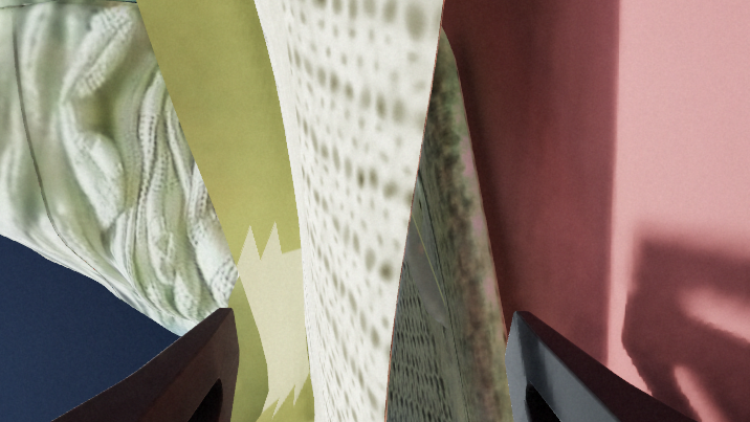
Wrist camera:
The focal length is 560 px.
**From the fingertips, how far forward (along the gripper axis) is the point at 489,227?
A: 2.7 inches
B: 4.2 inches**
A

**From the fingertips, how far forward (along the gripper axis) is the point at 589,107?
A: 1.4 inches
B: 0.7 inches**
B

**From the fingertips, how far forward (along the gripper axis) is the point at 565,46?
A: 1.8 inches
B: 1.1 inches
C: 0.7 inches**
B

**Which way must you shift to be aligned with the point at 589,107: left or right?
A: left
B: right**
B

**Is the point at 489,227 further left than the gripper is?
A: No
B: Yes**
A

